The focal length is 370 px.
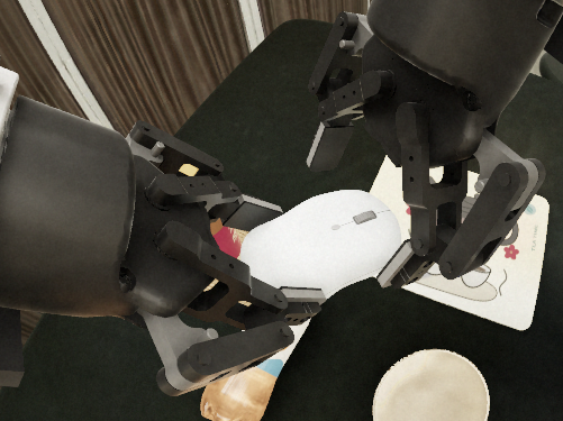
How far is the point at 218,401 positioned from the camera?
326 mm

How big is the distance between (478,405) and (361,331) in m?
0.161

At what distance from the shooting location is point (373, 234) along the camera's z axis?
21.2 centimetres

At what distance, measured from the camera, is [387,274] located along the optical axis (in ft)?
0.603

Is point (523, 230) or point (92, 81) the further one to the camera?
point (92, 81)

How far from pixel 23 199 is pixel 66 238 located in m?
0.017

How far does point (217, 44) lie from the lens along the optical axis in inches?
38.58

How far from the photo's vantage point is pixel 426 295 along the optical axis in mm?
409

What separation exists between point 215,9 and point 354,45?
867mm

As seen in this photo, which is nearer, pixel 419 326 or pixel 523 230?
pixel 419 326

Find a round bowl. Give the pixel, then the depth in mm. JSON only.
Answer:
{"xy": [425, 396], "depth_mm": 344}

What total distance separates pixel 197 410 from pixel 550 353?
42.9 cm

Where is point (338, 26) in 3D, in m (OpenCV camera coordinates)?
(0.031, -0.102, 0.183)

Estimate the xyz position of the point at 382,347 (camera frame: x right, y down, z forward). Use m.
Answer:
(0.114, 0.159, 0.391)

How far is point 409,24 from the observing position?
0.110 m

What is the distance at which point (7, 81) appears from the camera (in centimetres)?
8.3

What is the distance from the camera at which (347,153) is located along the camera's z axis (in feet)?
1.800

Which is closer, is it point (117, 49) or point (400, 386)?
point (400, 386)
